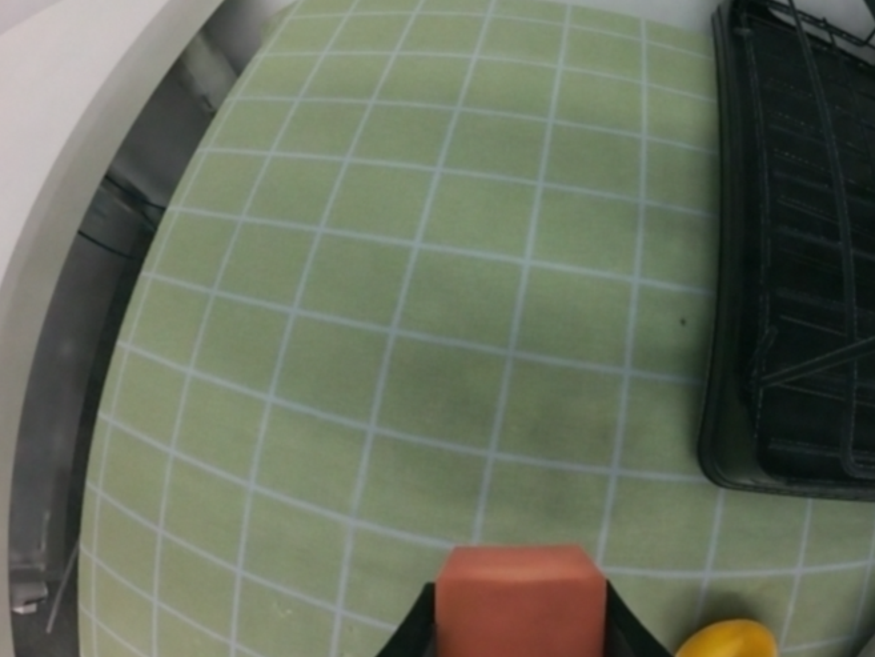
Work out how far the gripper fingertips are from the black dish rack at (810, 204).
Approx. 21.2 cm.
